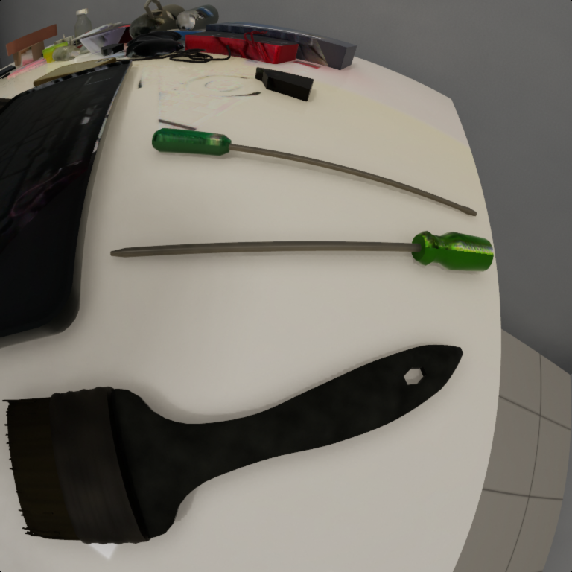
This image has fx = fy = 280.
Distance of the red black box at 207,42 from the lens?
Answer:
about 32 cm
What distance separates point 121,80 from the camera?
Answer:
about 20 cm
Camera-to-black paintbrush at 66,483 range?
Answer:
about 5 cm
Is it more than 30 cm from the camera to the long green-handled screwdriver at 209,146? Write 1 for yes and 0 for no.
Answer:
0
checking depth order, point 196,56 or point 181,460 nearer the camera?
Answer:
point 181,460
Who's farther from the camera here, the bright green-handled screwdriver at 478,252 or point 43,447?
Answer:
the bright green-handled screwdriver at 478,252
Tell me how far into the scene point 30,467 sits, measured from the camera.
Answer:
about 5 cm
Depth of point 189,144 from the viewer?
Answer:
about 15 cm
